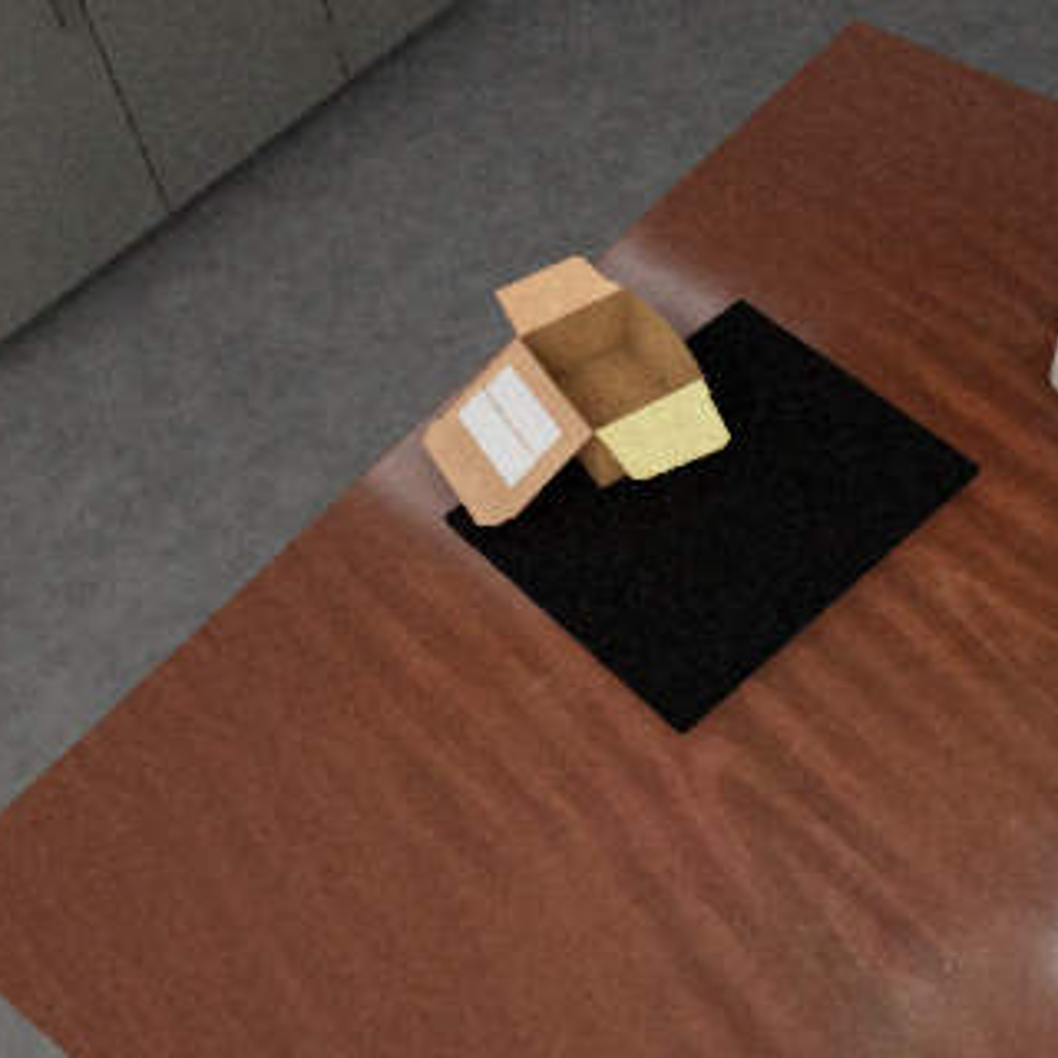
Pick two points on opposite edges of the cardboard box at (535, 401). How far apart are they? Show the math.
Real span ≈ 19.5 cm
Endpoints: (428, 449), (681, 337)
Span in pixels = sqrt((681 - 428)^2 + (449 - 337)^2) = 277 px
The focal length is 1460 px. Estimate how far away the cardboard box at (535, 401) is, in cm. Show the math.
Depth = focal length * real span / span in pixels = 1460 * 19.5 / 277 = 102.8 cm
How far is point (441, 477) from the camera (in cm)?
104.2
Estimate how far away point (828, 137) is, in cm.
125.3
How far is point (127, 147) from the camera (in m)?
2.18
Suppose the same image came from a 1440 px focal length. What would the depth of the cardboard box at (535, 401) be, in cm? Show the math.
Depth = focal length * real span / span in pixels = 1440 * 19.5 / 277 = 101.4 cm
